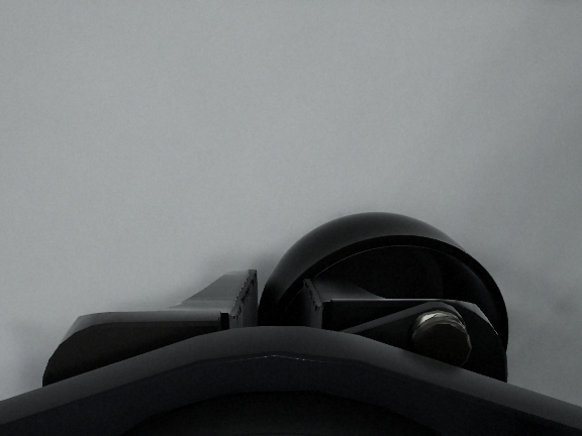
1. What's the camera's distance to the spot at <262, 127> (inches)? Just the number.
8.4
2. What's the camera's distance to the spot at <135, 299> (inches)? Just the number.
9.3
3. What's the camera's distance to the spot at <312, 66> (inches)? Just the number.
8.1
4. What's the camera's distance to the spot at <77, 242> (inches)? Just the number.
8.9
5. What's the camera's distance to the spot at <133, 34> (inches)? Just the number.
7.9
6. What's the camera's distance to the spot at <468, 287> (inches)? Just the number.
6.9
7. depth of the spot at <507, 433>
Answer in inches. Just the number.
3.2
8. Please compute the straight-line distance between the spot at <133, 34> and the spot at <262, 127>. Answer in inches. Just the number.
1.6
